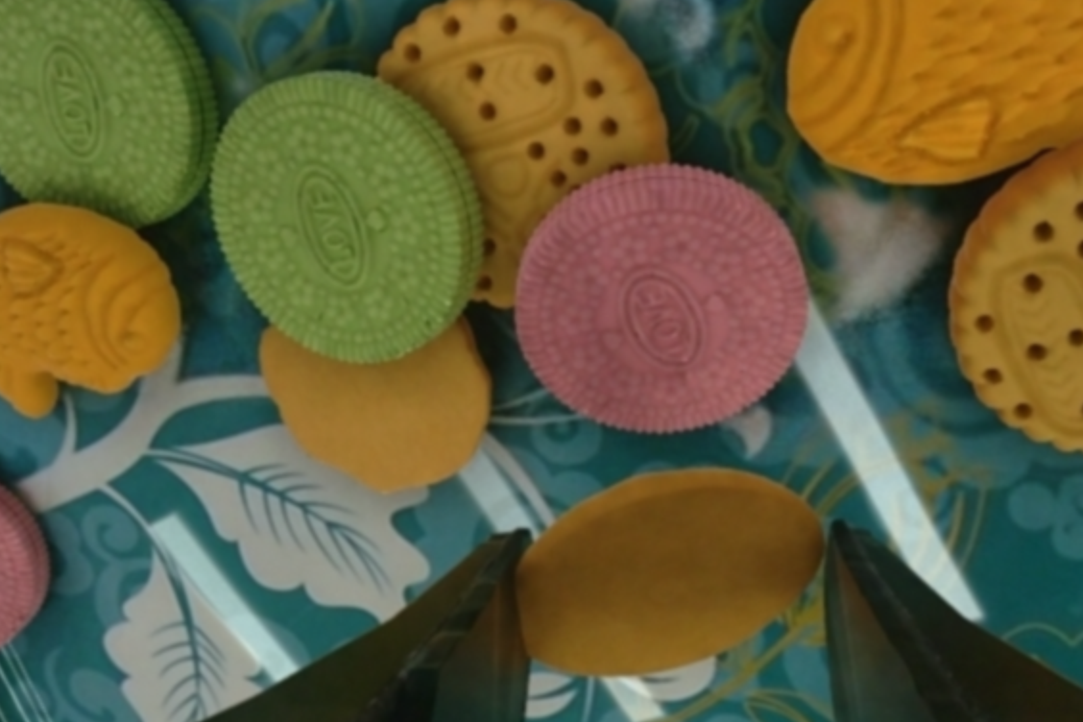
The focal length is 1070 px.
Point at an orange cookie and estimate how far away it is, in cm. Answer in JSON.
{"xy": [726, 544], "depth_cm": 13.7}
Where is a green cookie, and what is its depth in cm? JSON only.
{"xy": [327, 217], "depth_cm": 16.5}
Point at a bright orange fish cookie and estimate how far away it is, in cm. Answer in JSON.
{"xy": [16, 271], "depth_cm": 18.4}
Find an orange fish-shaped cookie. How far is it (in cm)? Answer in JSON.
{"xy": [911, 47], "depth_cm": 13.9}
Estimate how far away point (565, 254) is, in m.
0.154
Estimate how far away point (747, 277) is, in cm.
15.9
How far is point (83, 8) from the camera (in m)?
0.173
